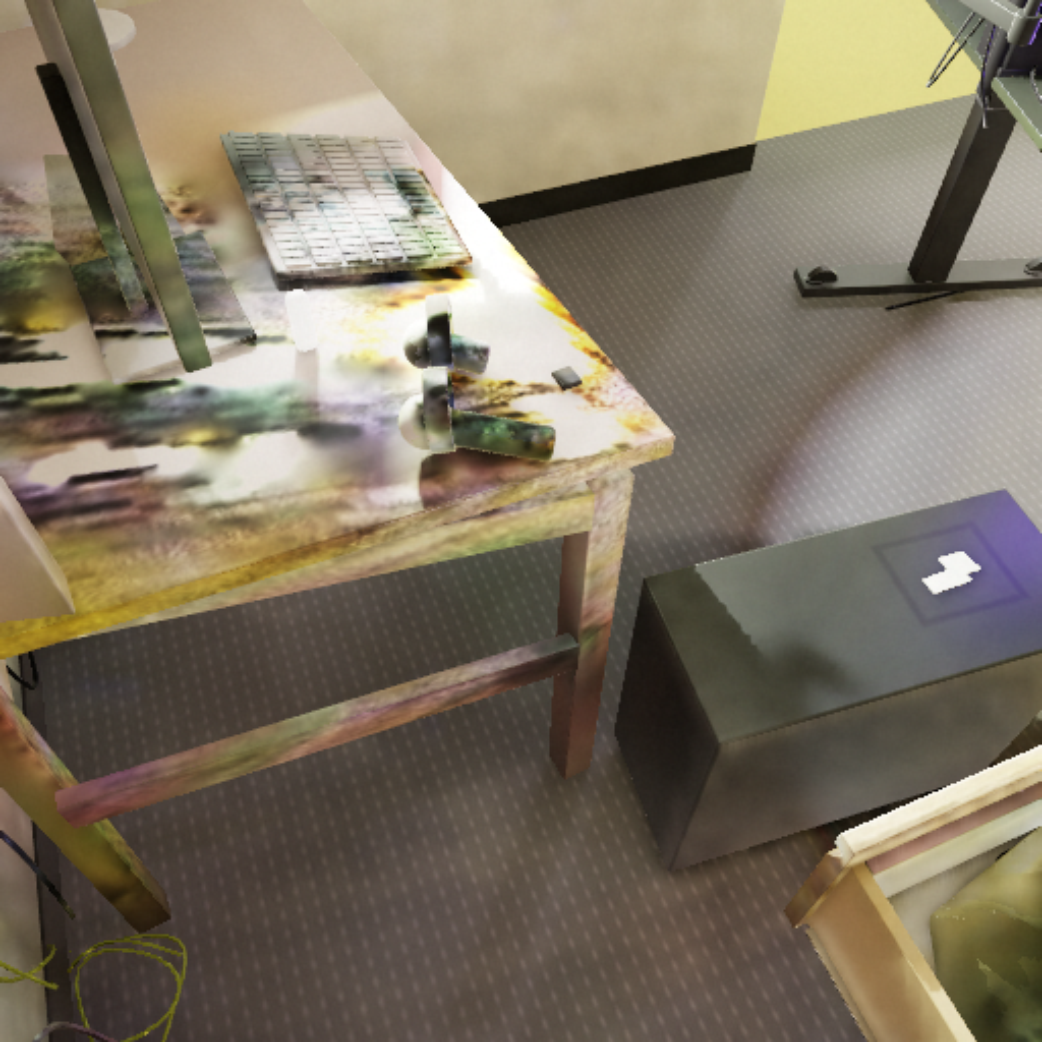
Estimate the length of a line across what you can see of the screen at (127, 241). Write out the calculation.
True size ≈ 32.0 cm
Opposite edges: (42, 65), (190, 372)
Apparent size = √((190 − 42)² + (372 − 65)²) = 341 px
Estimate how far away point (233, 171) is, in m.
1.262
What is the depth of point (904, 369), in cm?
212.8
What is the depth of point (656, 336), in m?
2.188
